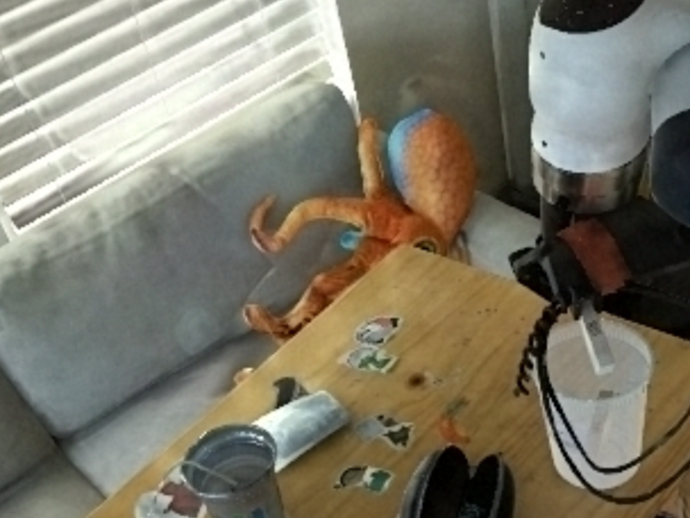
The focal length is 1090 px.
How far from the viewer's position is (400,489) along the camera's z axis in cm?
113.1

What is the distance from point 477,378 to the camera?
4.076 ft

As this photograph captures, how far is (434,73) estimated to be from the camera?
2.72 metres

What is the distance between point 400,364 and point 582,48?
61.5 centimetres

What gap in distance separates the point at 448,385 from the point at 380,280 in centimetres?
22.6

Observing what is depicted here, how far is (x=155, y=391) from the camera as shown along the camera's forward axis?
215.4cm

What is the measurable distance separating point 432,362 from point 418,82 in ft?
5.00

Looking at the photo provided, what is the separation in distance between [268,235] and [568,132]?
141.1cm

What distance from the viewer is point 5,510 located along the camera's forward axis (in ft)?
6.40

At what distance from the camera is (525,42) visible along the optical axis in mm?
2868

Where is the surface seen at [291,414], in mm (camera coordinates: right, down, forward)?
(-61, 178, 1236)

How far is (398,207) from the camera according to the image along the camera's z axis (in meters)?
2.12

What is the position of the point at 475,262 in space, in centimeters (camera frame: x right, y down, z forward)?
(25.2, 0.8, 213.2)

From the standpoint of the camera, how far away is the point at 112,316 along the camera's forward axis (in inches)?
79.95
